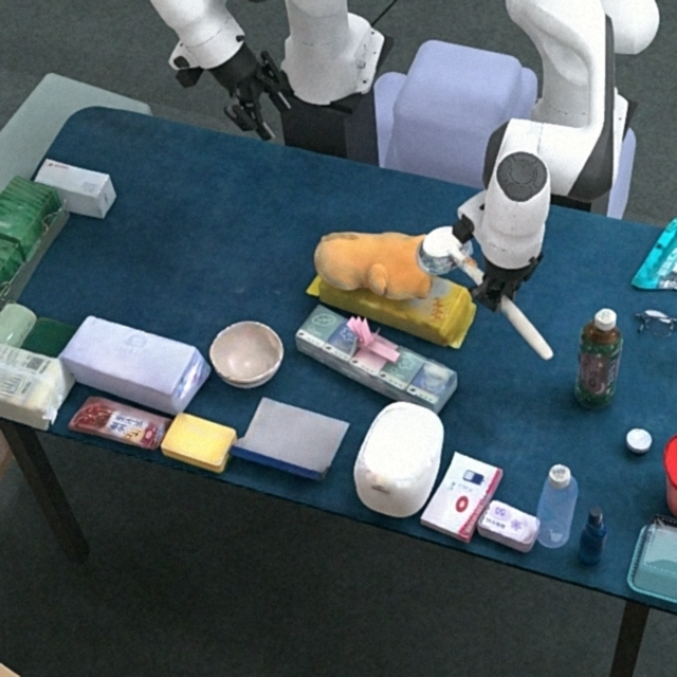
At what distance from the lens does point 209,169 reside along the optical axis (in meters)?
2.724

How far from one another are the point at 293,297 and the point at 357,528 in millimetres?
761

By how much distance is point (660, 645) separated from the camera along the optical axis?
115.04 inches

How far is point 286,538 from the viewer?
3.117m

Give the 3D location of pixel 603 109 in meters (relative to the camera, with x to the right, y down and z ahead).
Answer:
(0.367, -0.318, 2.011)

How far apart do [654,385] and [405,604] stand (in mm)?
872

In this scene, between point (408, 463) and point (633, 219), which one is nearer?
point (408, 463)

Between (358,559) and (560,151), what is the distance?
1.322m

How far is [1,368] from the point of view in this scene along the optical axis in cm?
240.5

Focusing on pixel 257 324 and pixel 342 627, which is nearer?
pixel 257 324

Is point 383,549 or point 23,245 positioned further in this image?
point 383,549

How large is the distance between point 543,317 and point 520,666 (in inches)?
32.39

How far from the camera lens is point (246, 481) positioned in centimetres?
233.9

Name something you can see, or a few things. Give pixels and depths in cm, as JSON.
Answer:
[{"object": "white rounded container", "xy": [383, 475], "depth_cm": 218.9}, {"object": "eyeglasses", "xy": [659, 327], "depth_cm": 244.8}, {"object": "lavender tissue pack", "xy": [129, 374], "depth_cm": 237.2}, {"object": "green rectangular package", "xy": [28, 267], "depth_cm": 258.6}]

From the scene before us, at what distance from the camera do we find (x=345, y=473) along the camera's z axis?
2335 mm

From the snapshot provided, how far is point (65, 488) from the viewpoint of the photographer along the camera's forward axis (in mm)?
3227

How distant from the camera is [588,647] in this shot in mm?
2930

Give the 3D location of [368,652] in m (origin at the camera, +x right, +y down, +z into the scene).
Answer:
(0.062, 0.640, 2.958)
